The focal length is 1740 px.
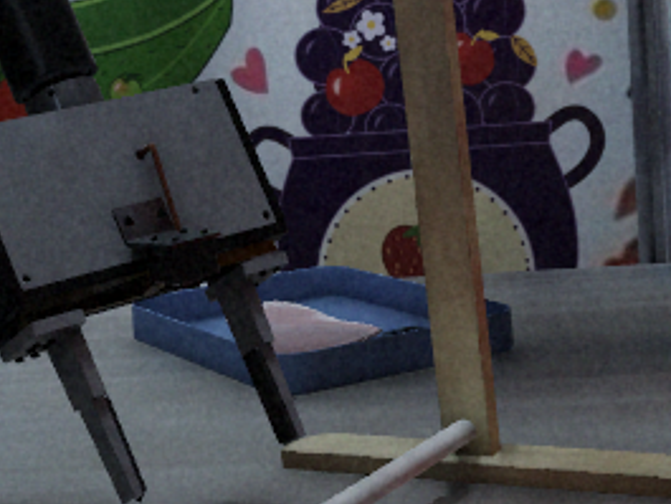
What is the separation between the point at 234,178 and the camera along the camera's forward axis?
2.686 feet

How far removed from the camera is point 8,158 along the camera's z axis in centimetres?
75.5

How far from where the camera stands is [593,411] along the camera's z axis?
3.345 feet

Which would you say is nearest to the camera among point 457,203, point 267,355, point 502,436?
point 267,355

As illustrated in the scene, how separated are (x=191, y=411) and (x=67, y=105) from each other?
34.9 centimetres

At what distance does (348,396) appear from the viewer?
1.100 meters

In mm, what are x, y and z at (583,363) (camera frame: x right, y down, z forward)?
(160, 72, 1135)

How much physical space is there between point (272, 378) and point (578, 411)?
27.7 centimetres

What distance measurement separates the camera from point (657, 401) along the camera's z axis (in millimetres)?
1030

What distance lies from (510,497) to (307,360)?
25.9cm

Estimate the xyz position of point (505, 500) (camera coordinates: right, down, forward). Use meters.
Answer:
(0.084, 0.123, 0.872)

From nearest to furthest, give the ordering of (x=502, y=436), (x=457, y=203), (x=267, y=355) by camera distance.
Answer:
(x=267, y=355)
(x=457, y=203)
(x=502, y=436)

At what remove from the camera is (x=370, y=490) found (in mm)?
805

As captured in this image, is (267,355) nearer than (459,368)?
Yes

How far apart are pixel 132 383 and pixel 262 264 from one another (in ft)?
1.289

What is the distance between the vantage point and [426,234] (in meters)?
0.886

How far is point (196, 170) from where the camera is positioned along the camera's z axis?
808 millimetres

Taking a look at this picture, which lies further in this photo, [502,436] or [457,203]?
[502,436]

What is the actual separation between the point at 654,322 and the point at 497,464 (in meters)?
0.375

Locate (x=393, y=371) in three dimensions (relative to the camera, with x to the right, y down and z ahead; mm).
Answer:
(38, 77, 1137)

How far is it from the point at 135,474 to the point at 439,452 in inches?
7.12

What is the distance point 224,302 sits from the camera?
82.3 cm
